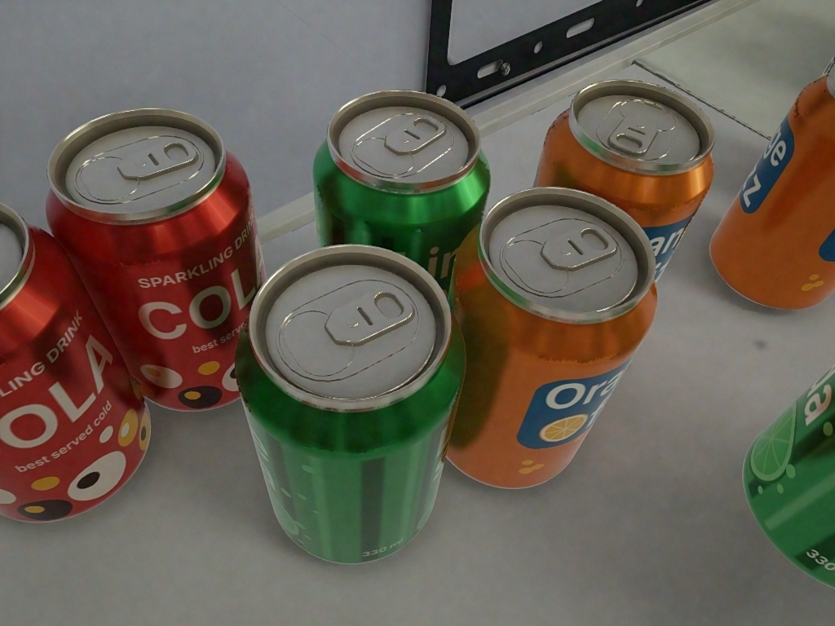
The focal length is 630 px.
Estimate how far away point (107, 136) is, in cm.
21.4
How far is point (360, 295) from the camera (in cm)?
17.8
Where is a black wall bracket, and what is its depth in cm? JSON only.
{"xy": [465, 76], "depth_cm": 43.5}
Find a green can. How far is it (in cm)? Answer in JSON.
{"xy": [371, 385], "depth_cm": 16.0}
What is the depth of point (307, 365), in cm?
16.3
